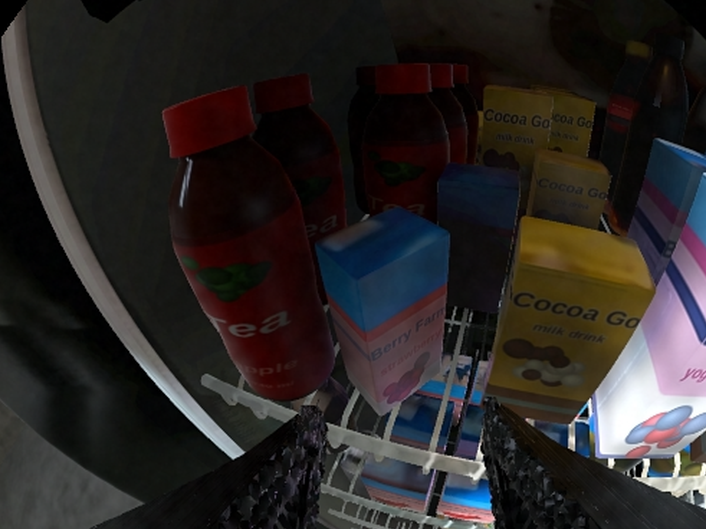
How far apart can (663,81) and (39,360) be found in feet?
1.552

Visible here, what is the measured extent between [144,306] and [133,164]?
0.199 feet

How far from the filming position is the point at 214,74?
0.133m

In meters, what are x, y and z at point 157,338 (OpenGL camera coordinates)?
(-0.093, -0.032, -0.131)

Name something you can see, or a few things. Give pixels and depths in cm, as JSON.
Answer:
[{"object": "yellow carton", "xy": [564, 314], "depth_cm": 8.2}, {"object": "small blue topped carton", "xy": [384, 341], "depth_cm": 10.9}, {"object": "red bottle", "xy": [272, 341], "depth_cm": 11.9}]

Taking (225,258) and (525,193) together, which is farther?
(525,193)

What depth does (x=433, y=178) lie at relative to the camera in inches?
6.51

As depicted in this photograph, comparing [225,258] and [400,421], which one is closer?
[225,258]

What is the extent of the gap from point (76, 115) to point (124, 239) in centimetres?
5.4

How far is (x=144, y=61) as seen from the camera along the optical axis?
0.097 m

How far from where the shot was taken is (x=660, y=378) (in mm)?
65

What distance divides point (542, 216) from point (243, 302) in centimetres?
17.2

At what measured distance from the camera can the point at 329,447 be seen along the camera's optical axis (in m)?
0.246

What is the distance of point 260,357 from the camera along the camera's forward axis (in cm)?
12.3

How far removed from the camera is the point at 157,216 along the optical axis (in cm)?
12.5

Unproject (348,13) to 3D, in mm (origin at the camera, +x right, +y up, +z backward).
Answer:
(-12, 215, -219)

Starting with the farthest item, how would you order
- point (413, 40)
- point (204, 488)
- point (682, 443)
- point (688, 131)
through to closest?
point (413, 40) → point (688, 131) → point (682, 443) → point (204, 488)

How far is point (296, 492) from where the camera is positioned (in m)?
0.073
